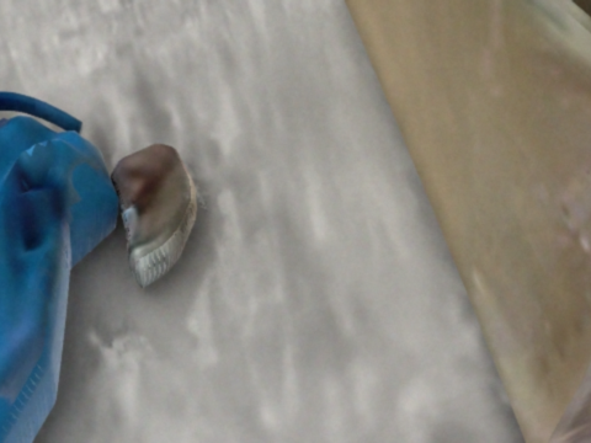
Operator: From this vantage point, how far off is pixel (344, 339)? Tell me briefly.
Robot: 47.8cm, roughly.
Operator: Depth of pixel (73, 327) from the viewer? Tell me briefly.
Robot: About 47.5cm from the camera.
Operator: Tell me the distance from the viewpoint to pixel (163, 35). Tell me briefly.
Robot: Around 54.2cm.
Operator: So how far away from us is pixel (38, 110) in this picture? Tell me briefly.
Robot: That's 48.4cm.
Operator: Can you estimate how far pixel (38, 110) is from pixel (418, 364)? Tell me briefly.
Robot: Roughly 16.3cm in a straight line.
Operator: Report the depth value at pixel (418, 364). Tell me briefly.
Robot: It's about 47.4cm away.
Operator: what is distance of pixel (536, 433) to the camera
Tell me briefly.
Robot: The depth is 44.8cm.
